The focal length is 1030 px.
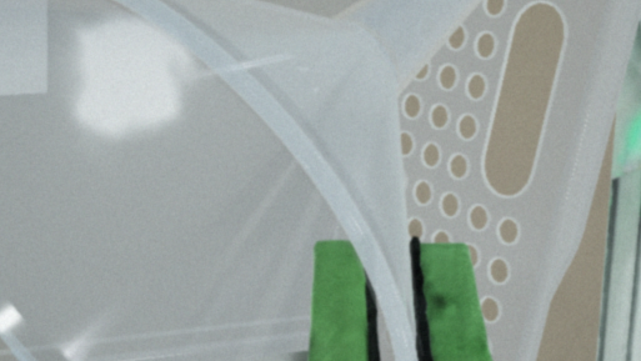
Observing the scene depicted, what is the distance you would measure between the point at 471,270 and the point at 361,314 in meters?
0.02

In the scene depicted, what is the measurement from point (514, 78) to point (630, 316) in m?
0.39

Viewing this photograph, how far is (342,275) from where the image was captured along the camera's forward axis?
0.13 metres

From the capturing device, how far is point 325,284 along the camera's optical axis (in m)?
0.13

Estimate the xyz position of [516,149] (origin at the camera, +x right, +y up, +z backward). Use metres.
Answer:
(0.070, 0.011, -0.366)

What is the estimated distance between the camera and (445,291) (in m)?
0.13

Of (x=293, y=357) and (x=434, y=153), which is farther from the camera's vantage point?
(x=434, y=153)

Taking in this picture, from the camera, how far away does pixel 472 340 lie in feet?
0.40

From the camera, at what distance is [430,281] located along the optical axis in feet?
0.43

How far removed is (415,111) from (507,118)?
43mm

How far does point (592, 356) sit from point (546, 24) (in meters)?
0.15

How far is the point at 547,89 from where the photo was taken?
0.36 meters

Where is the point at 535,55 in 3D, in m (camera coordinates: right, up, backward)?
(0.075, 0.043, -0.356)

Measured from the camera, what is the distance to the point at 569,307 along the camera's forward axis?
1.355ft

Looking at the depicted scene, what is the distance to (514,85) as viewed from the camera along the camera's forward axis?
1.164ft

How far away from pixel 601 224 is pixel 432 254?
286 millimetres

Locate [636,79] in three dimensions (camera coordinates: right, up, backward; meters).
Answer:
(0.182, 0.058, -0.588)

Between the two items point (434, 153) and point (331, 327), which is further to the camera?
point (434, 153)

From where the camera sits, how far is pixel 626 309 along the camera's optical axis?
68.2cm
